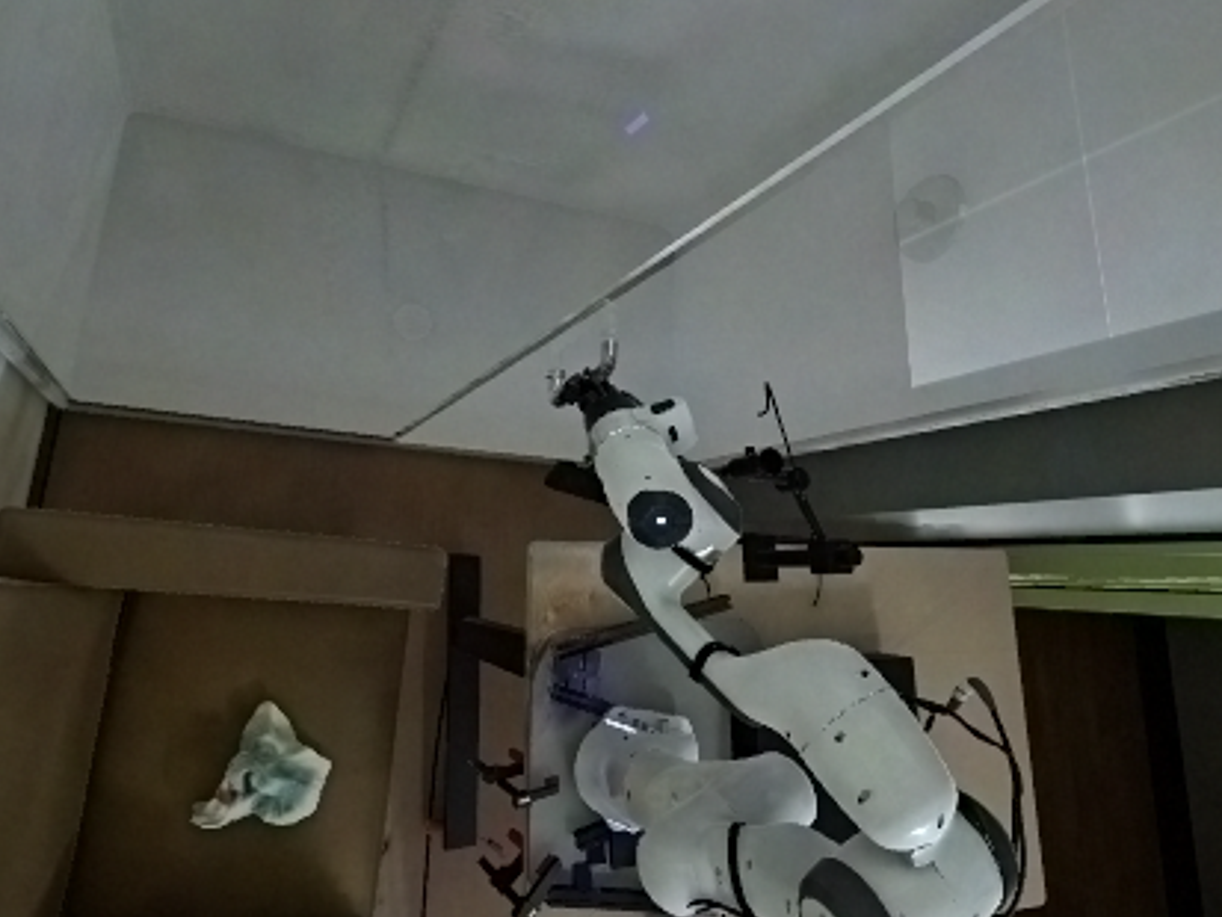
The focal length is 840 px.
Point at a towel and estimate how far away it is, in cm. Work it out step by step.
Location: (273, 755)
Edges: (231, 762), (310, 813)
Apparent size = sqrt((310 - 231)^2 + (813 - 762)^2) = 94 px
Actual size ≈ 16.7 cm
Depth = focal length * actual size / apparent size = 840 * 16.7 / 94 = 149.2 cm
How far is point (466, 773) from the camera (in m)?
1.95
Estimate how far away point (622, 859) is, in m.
1.35
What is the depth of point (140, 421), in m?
1.97
